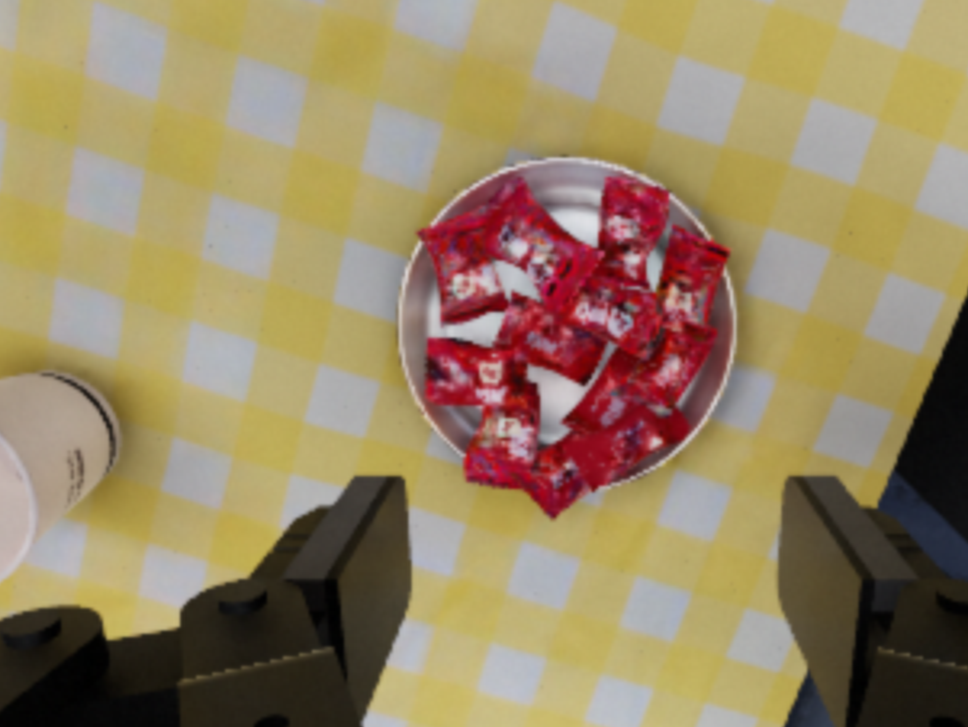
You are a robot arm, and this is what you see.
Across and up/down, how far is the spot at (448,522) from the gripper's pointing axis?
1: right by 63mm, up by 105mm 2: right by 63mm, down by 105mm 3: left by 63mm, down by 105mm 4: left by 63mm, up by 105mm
3
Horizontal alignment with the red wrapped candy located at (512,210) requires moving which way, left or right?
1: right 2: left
2
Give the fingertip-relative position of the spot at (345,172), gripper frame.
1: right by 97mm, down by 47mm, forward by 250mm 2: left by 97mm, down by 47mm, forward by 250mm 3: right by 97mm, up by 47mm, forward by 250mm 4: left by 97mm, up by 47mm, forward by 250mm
4
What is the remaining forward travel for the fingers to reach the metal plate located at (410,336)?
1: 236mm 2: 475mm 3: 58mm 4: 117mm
1
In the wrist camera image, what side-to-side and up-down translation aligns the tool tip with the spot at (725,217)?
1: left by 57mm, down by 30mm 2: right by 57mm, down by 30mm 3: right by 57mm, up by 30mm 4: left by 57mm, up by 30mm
3
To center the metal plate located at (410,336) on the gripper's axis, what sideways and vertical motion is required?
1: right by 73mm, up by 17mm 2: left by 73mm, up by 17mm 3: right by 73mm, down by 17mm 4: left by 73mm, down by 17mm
4
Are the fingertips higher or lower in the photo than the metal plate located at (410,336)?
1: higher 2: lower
2
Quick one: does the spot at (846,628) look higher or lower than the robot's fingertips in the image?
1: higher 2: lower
2
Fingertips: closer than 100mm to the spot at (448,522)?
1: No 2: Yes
1
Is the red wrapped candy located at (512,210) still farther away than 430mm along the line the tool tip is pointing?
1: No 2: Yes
1
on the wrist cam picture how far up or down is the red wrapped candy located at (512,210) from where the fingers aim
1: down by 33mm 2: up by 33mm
2
